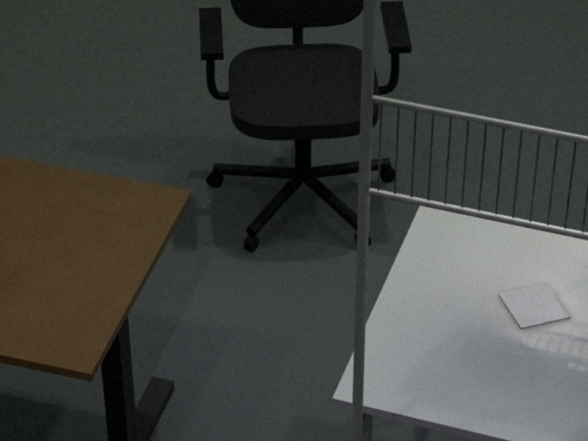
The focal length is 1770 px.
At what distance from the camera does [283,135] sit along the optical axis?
5517 mm

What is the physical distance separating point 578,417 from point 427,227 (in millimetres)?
769

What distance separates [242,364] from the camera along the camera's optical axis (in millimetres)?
5359

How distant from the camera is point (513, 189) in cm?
602.6

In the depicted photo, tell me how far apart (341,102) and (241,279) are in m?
0.650

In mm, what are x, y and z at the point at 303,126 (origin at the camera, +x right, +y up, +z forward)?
(31, 291, 5500)

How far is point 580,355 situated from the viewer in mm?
4317

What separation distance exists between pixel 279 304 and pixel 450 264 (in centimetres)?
109.7

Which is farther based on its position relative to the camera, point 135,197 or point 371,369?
point 135,197

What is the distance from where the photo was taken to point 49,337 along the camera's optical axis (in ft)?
14.384

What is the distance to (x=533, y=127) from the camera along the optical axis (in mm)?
3376

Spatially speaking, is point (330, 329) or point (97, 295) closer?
point (97, 295)

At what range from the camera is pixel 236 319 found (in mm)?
5519

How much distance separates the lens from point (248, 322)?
550.7 centimetres

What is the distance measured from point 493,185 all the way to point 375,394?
196.5cm

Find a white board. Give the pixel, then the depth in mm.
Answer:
(546, 306), 4447 mm

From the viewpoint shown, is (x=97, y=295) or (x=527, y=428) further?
(x=97, y=295)

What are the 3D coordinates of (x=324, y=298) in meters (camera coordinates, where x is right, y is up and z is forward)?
(0.097, -0.246, 5.594)
